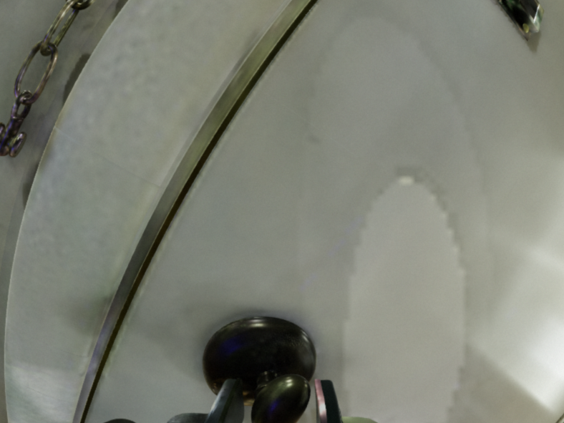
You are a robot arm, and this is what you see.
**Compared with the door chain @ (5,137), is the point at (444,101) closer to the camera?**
No.

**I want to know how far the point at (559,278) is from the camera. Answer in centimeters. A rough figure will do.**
17 cm.

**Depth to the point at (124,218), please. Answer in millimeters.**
91 mm.

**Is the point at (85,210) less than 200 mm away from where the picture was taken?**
Yes.

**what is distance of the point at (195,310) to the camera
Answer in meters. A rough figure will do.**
0.12 m.

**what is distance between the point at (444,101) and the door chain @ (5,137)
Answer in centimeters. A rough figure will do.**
17 cm.

